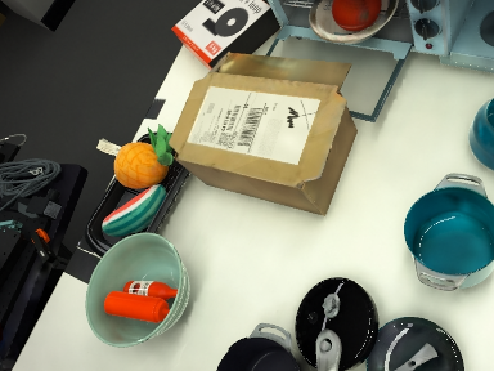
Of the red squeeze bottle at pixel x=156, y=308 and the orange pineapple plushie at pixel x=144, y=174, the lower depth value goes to the red squeeze bottle.
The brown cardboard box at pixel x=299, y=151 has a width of 279 mm.
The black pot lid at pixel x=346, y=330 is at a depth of 567 mm.
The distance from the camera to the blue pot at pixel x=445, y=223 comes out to 618 mm.
